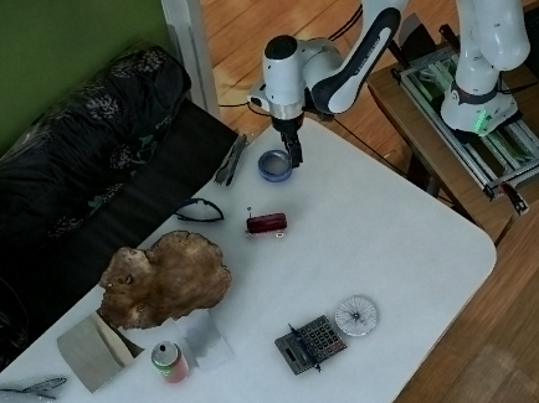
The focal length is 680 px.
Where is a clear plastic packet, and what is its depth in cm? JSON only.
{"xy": [45, 396], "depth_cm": 152.9}
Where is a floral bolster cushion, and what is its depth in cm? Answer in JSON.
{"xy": [118, 129], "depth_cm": 203.5}
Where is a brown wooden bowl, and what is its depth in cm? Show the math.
Position in the image: (186, 272)
Endpoints: (103, 298), (222, 261)
Size in the image = sqrt((222 - 103)**2 + (298 - 261)**2) = 125 px
Physical size ~ 29.1 cm
Distance = focal length * physical size / size in the image = 680 * 29.1 / 125 = 158.3 cm
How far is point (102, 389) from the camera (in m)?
1.553
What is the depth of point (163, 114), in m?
2.119
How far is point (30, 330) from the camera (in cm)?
183.1
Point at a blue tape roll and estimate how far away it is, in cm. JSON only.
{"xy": [283, 177], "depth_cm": 185.0}
